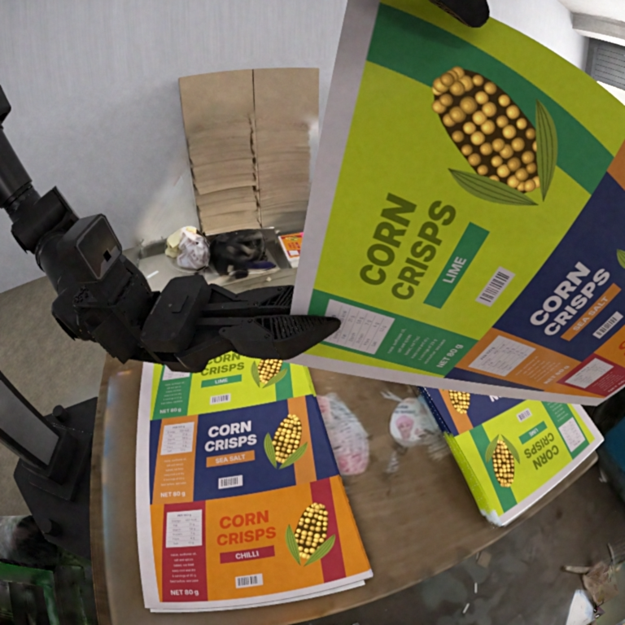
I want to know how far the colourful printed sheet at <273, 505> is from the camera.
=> 38.9 cm
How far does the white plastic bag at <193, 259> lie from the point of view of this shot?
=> 198.2 cm
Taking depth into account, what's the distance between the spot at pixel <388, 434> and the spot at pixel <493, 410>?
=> 19.4 cm
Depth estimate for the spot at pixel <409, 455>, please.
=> 46.7 cm
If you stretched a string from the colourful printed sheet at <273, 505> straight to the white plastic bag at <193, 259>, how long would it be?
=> 186.3 cm
